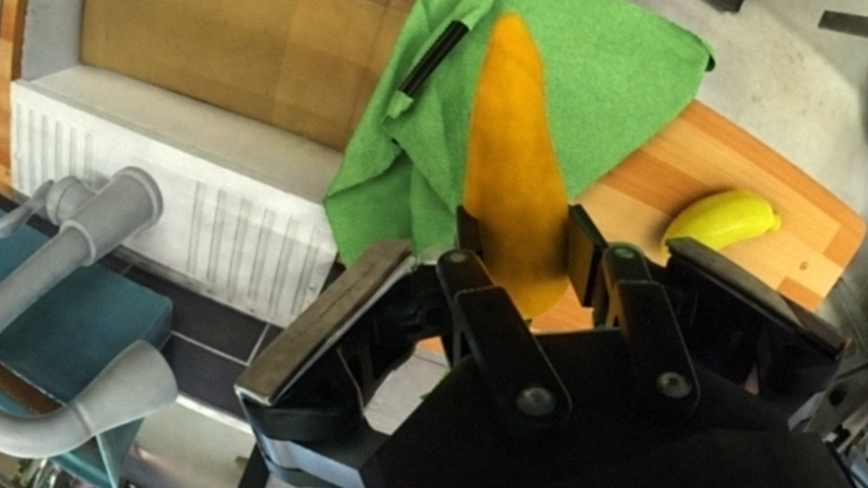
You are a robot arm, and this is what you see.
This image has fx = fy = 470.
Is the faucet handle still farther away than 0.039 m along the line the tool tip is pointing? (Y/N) Y
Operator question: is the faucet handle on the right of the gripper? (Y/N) N
